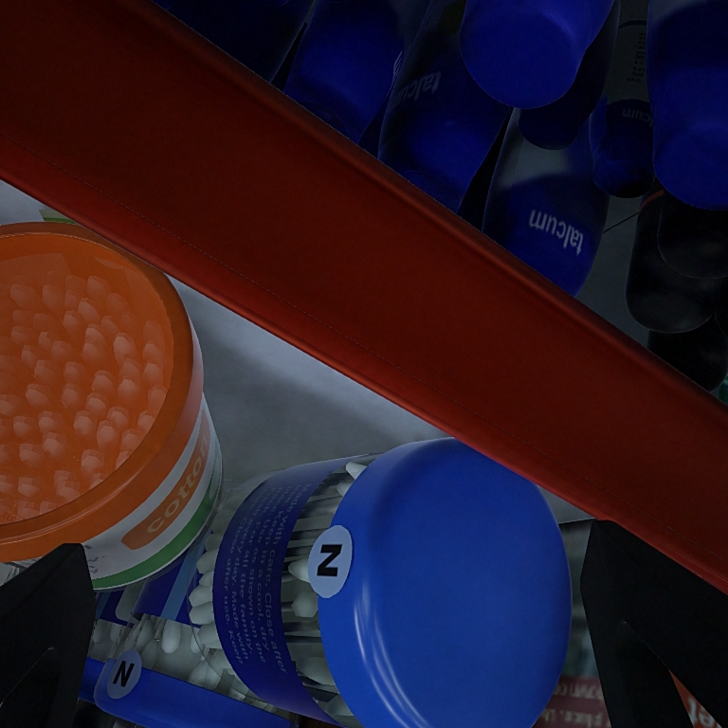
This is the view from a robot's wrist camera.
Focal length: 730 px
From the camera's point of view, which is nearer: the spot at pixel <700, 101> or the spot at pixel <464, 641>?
The spot at pixel <464, 641> sits closer.
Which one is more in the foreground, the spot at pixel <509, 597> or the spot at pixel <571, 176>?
Pretty sure it's the spot at pixel <509, 597>.
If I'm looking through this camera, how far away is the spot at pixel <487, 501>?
Roughly 170 millimeters.
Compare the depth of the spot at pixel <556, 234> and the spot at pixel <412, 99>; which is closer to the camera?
That would be the spot at pixel <412, 99>.
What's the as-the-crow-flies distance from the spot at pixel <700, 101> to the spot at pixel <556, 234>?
approx 133 millimeters
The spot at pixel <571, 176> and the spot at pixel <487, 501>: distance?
Approximately 280 millimeters.
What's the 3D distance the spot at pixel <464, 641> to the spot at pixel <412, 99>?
Best guess: 251 millimeters.
